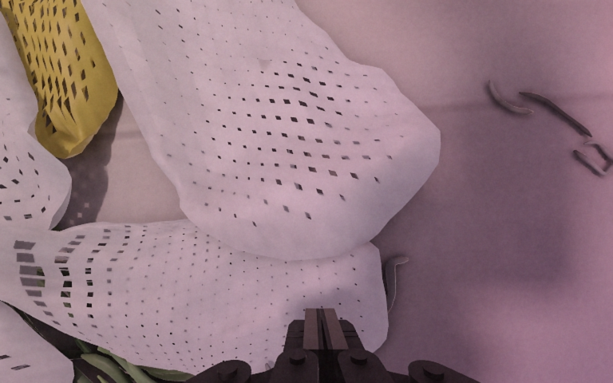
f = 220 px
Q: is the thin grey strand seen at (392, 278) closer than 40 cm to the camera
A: Yes.
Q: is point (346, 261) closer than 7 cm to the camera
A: No.
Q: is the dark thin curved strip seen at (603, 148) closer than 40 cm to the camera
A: Yes.
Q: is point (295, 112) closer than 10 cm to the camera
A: No.
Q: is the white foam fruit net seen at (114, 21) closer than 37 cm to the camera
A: Yes.
